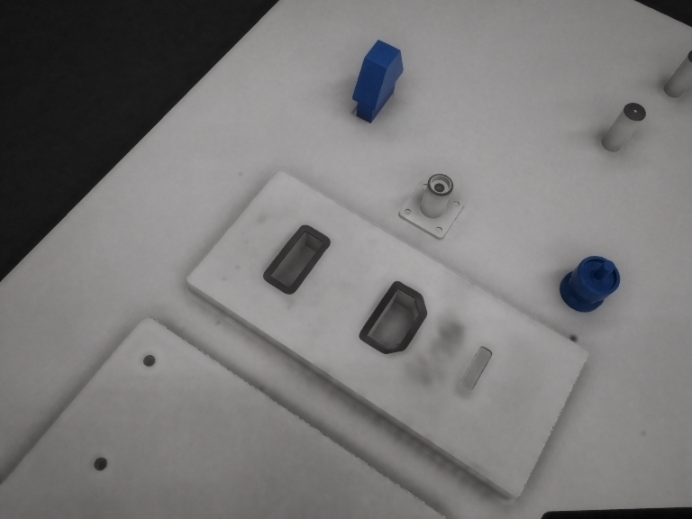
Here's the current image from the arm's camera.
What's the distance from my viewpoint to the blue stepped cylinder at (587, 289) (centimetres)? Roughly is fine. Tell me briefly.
19 centimetres.
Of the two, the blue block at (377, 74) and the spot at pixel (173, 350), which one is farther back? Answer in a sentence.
The more distant is the blue block at (377, 74).
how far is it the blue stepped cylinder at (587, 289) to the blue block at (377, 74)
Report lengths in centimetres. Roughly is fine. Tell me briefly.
Around 10 centimetres, point to point.
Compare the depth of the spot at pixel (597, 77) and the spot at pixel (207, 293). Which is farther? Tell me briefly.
Looks like the spot at pixel (597, 77).
